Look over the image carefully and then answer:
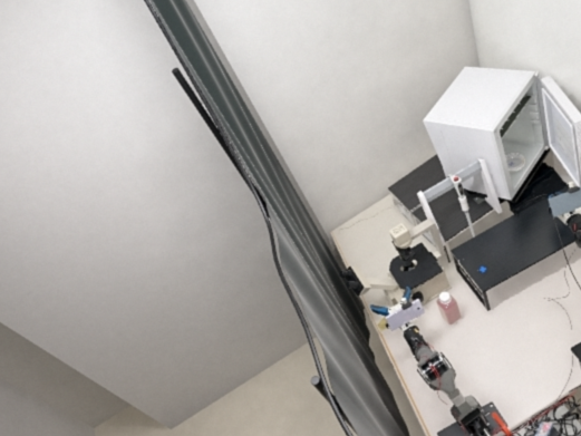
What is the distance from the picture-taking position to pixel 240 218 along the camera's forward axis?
255.6cm

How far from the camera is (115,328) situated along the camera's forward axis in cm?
266.2

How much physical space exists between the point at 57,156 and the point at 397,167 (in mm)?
1528

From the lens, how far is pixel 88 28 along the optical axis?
1828 millimetres

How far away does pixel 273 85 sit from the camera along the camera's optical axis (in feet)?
7.270

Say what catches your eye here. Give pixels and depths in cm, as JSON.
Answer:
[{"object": "black raised platform", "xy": [515, 238], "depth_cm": 224.7}, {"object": "incubator", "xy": [487, 106], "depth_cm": 216.4}, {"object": "white capped bottle", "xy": [448, 306], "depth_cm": 219.3}]

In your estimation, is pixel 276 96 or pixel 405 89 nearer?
pixel 276 96

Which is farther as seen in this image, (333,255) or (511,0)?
(333,255)

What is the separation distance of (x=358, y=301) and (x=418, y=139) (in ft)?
3.333

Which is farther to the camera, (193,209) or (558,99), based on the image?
(193,209)

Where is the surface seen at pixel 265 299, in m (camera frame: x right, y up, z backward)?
(-0.128, -0.426, -2.964)

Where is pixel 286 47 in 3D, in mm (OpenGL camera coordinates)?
(-16, 635, -2140)

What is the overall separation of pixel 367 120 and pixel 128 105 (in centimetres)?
102.7

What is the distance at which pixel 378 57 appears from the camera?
2.330 meters

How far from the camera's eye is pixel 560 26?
1.916m

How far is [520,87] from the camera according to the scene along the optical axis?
215.5 cm

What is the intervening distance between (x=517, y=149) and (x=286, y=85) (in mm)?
1030

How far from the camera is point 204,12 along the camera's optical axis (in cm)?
194.3
